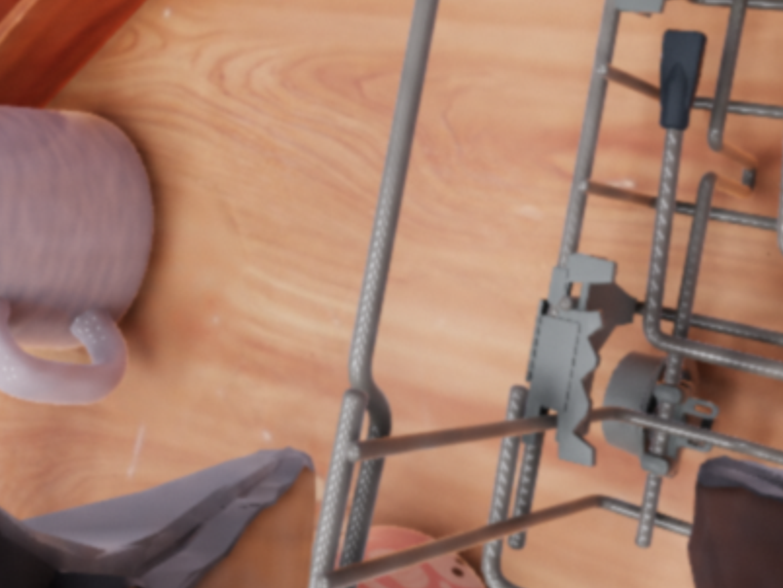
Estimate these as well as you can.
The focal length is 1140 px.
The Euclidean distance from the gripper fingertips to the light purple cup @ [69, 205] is three hundred fifty-eight millimetres.
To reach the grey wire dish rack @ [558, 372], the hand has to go right.
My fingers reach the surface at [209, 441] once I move eighty-two millimetres to the left, two hundred fifty-one millimetres down and two hundred forty-five millimetres forward.
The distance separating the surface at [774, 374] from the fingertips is one hundred ninety-four millimetres.
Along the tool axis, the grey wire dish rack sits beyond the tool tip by one hundred twenty-eight millimetres.
